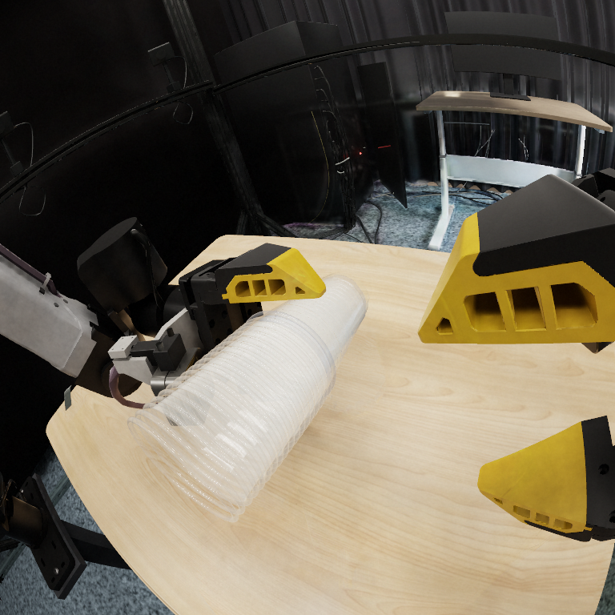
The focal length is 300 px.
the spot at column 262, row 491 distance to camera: 26.3 centimetres
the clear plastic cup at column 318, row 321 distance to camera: 18.0 centimetres
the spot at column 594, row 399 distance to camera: 21.6 centimetres
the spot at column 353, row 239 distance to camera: 166.4 centimetres
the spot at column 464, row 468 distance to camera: 22.8 centimetres
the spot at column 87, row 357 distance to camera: 21.5 centimetres
